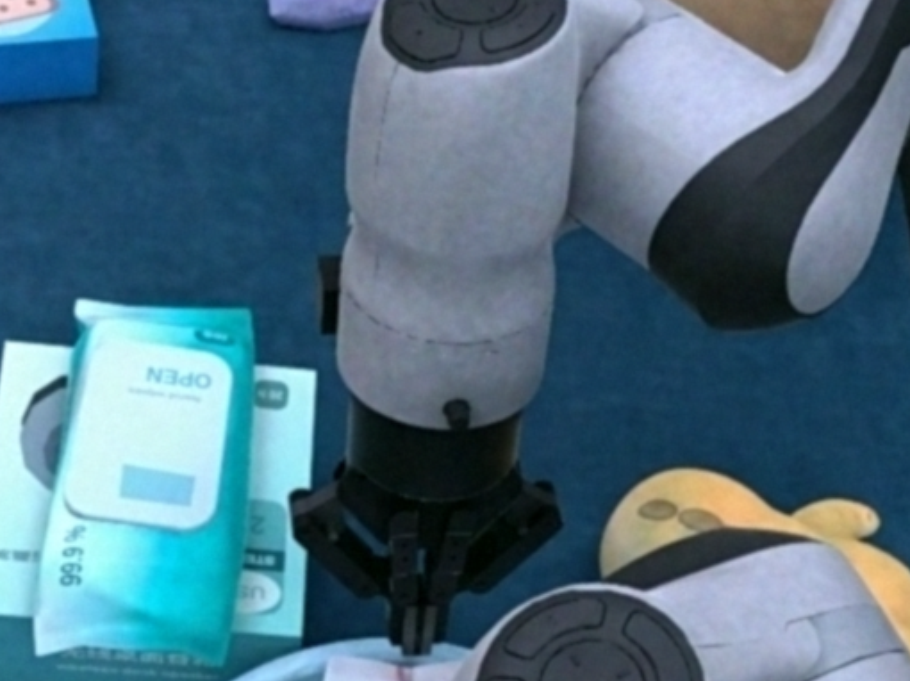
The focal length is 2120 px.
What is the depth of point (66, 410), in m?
1.081
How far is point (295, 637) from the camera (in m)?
1.060
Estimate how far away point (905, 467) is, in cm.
130.2
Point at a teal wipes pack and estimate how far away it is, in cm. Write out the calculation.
Pixel: (141, 453)
Opposite edges: (55, 476), (249, 488)
Apparent size = √((249 - 55)² + (488 - 476)²) = 194 px
True size ≈ 9.5 cm
Distance from the camera = focal length · true size / apparent size = 2120 · 9.5 / 194 = 103.8 cm
